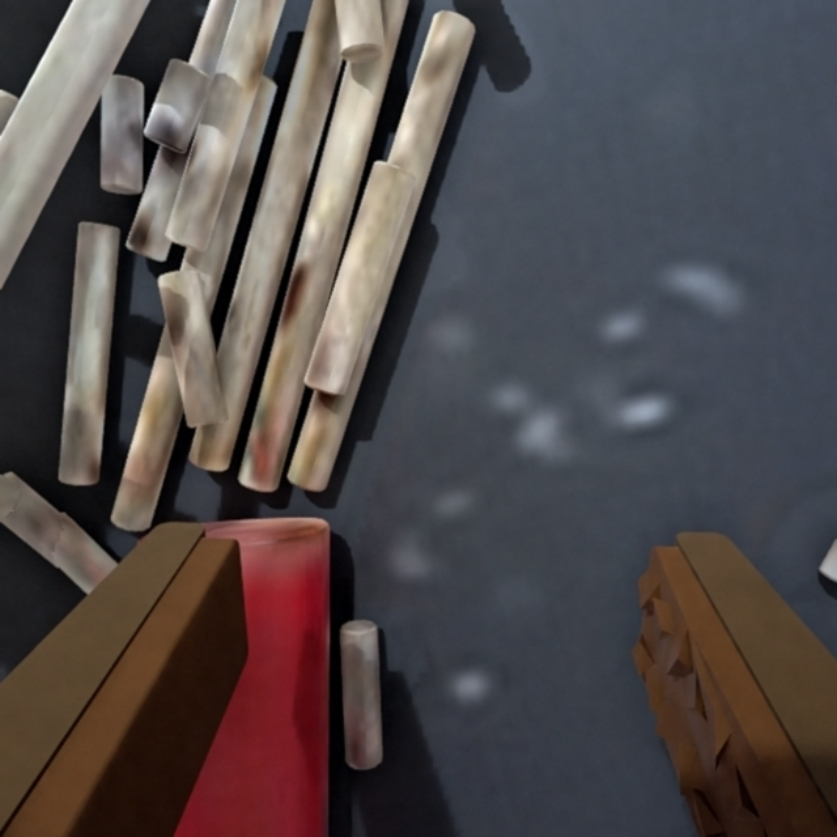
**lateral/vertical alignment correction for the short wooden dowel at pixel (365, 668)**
left by 9 mm, then down by 24 mm

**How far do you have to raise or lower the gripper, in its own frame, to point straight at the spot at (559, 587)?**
down by 14 mm

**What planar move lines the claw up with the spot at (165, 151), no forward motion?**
left by 35 mm, then up by 37 mm

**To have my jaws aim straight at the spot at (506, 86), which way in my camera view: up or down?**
up

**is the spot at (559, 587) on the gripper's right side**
yes

